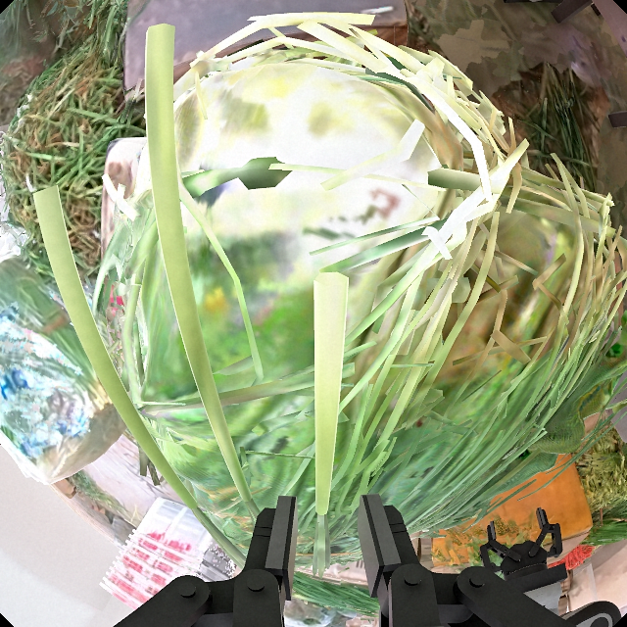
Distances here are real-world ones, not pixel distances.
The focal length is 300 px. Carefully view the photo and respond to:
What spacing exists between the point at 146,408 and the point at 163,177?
0.071m

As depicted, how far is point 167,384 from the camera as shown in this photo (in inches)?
3.24

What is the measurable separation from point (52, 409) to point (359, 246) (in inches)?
28.31

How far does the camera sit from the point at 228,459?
88 millimetres

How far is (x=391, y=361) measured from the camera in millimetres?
88

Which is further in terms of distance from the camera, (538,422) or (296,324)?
(538,422)

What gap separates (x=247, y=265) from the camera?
74 millimetres

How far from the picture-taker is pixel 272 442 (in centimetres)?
11.0

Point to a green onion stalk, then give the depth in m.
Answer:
(156, 87), 0.035 m

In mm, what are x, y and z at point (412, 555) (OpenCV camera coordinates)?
(31, 76, 68)

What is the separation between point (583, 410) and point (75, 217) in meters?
0.892

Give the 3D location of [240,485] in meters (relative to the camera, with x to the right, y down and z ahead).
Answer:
(-0.028, 0.065, 0.098)

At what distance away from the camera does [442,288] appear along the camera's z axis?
7.6 centimetres

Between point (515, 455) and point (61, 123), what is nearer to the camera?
point (515, 455)

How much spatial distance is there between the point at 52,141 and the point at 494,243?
72.0 centimetres

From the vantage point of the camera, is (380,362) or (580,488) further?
(580,488)

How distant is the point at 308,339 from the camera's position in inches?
3.26

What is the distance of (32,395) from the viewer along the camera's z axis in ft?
1.364
